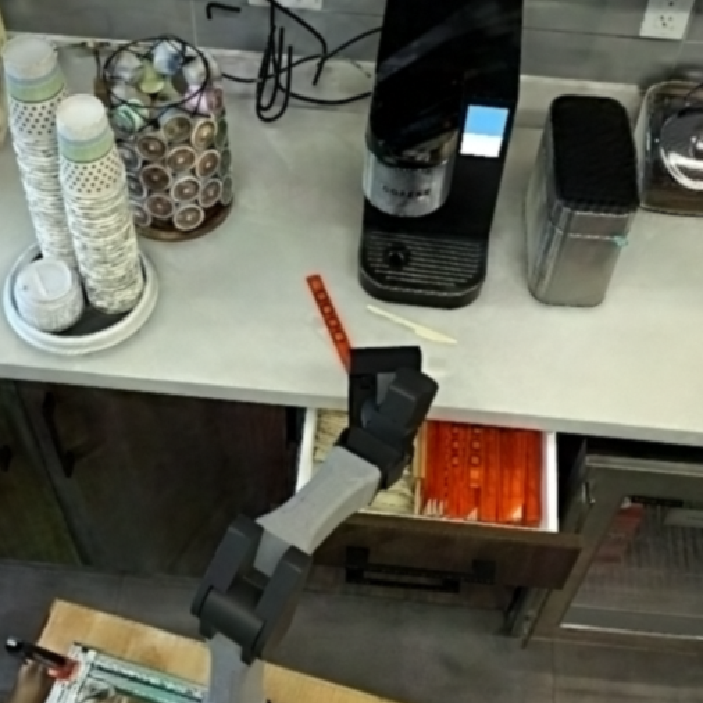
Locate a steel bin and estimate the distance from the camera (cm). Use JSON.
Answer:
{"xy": [577, 245], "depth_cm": 163.4}

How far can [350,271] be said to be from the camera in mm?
1779

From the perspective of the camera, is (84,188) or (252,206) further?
(252,206)

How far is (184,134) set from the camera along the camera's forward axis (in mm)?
1618

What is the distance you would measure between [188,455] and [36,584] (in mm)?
716

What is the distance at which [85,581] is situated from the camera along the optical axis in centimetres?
237.7

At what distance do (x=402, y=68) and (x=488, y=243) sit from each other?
335mm

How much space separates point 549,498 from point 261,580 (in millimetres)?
824

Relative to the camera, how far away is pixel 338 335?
5.574ft

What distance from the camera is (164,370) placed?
1.657 metres

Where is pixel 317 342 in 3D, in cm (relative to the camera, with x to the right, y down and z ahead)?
(-5.2, -1.4, 169.7)

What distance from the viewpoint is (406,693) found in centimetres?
226.8

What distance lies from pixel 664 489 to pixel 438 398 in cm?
38.0

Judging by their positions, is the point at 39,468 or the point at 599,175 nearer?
the point at 599,175

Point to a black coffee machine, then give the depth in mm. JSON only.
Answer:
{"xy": [432, 71], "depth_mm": 1569}

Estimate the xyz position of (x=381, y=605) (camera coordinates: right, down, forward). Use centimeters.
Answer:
(6.3, 53.7, 237.4)

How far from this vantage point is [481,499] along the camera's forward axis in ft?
5.563

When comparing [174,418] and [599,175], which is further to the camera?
[174,418]

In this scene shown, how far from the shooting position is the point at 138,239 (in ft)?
5.905
